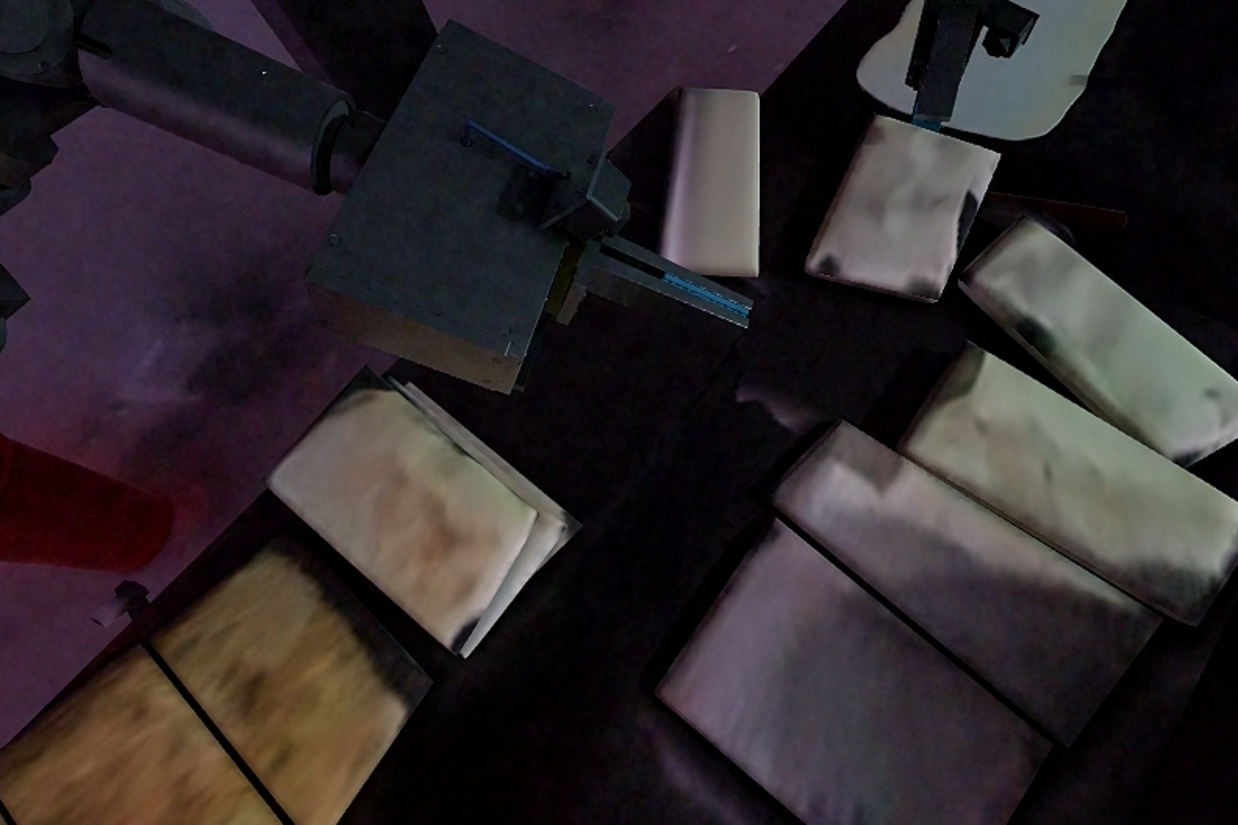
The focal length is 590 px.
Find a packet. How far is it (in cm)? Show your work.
Location: (400, 467)
Endpoints: (357, 568), (464, 448)
Apparent span = √((464 - 357)² + (568 - 448)²) = 161 px
True span ≈ 8.9 cm
Depth = focal length · true span / apparent span = 590 · 8.9 / 161 = 32.6 cm
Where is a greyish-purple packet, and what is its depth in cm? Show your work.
Location: (907, 802)
Endpoints: (788, 809), (926, 640)
Apparent span = √((926 - 788)² + (809 - 640)²) = 218 px
True span ≈ 10.9 cm
Depth = focal length · true span / apparent span = 590 · 10.9 / 218 = 29.5 cm
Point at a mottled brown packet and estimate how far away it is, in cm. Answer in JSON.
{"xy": [279, 635], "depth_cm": 35.8}
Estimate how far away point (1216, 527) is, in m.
0.302
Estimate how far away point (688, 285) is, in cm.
28.2
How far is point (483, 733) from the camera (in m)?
0.329
